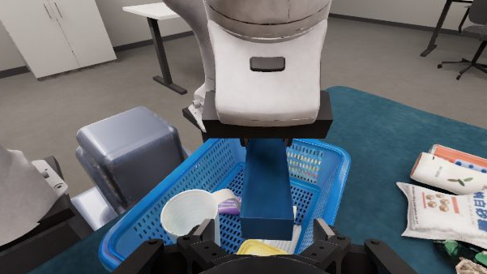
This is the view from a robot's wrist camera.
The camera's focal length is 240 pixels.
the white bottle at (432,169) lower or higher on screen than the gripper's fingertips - higher
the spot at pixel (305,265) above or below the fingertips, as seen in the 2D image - below
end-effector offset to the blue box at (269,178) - 0.6 cm to the right, 3.0 cm up and 7.6 cm forward
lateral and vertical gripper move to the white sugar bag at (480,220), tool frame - 36.1 cm to the right and 5.8 cm down
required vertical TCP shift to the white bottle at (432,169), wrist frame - 1.7 cm up
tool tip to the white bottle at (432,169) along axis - 28.6 cm
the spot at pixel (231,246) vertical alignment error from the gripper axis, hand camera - 10.8 cm down
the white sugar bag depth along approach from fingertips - 19.9 cm
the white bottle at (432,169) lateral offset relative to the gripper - 34.0 cm to the right
